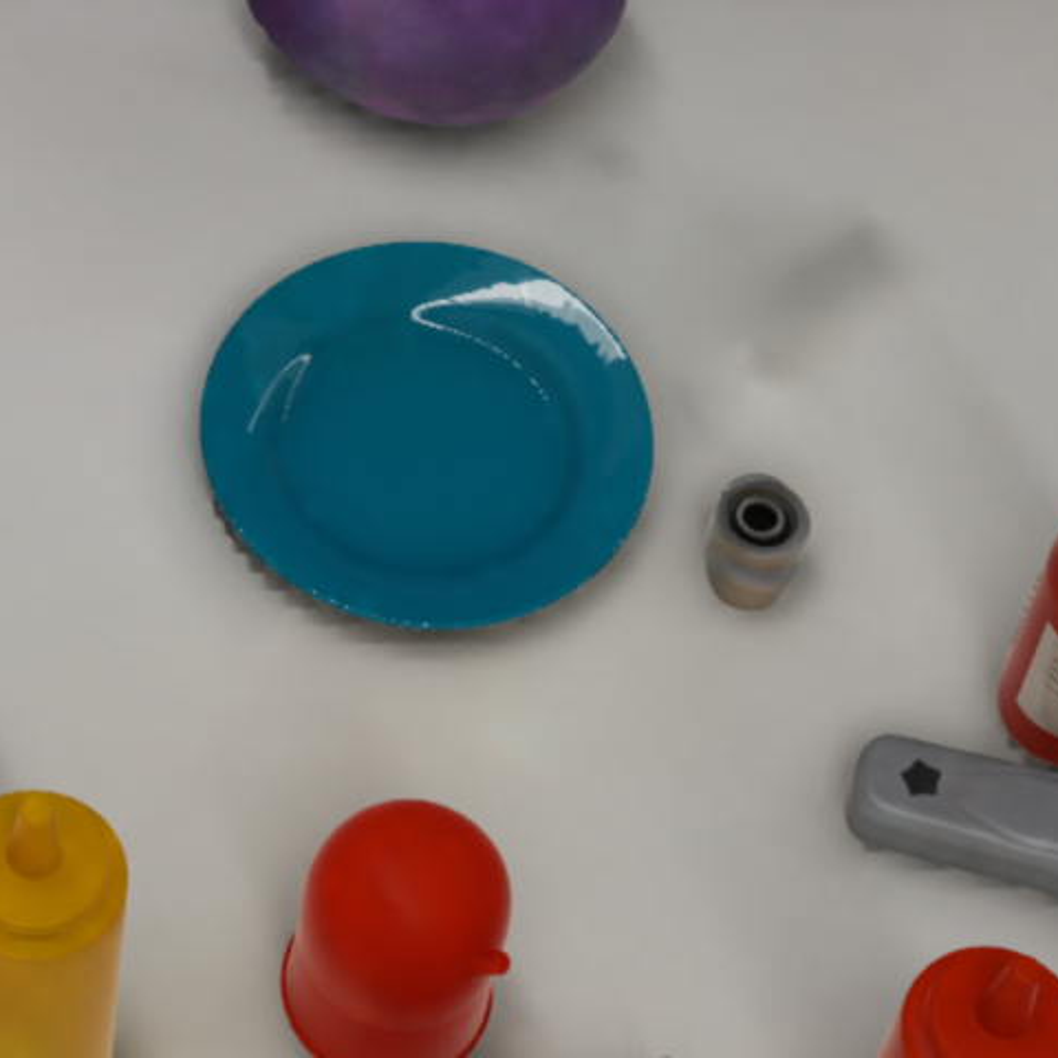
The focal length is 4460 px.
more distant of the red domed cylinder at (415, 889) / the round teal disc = The round teal disc.
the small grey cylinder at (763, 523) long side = 3 centimetres.
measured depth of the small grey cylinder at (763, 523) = 96 centimetres.
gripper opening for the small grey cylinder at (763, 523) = 2 centimetres.
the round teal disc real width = 10 centimetres.
